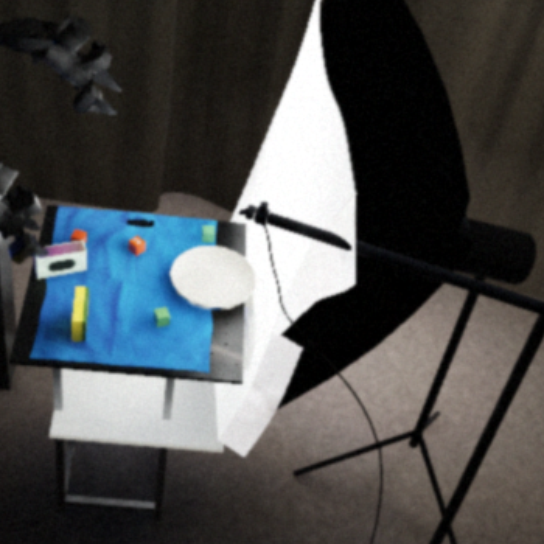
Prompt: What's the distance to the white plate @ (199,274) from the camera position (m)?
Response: approx. 2.3 m

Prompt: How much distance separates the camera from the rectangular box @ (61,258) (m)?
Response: approx. 2.2 m

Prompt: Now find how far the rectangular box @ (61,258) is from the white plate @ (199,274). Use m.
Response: approx. 0.3 m

